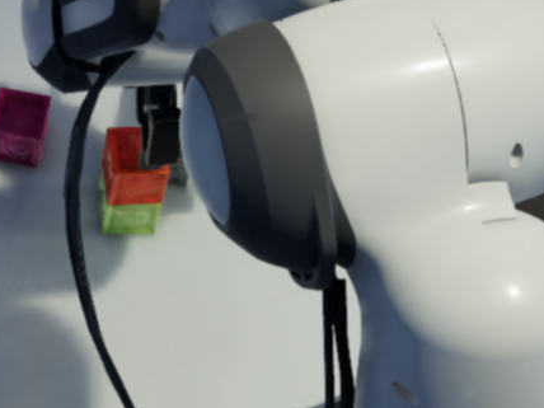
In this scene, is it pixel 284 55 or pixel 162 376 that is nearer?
pixel 284 55

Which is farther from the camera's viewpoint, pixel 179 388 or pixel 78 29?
pixel 179 388

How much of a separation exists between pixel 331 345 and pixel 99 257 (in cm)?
73.6

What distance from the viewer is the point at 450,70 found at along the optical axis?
1.985 ft

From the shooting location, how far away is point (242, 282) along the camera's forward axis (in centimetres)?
139.0

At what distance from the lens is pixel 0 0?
1514 millimetres

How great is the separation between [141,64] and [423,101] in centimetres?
41.2

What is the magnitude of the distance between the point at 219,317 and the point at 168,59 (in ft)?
1.437

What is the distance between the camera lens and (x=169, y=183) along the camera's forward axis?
1.431 metres

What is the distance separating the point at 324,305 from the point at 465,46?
0.139m

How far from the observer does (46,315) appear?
4.353 feet

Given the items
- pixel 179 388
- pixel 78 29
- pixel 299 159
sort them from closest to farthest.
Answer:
pixel 299 159 < pixel 78 29 < pixel 179 388

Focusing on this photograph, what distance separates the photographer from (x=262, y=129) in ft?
1.934

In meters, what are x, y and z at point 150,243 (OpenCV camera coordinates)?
(-0.120, 0.039, 1.393)

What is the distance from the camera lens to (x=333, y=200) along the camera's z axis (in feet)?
1.959

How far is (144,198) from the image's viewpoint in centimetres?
134.7

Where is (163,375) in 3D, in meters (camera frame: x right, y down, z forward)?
(-0.102, 0.161, 1.319)
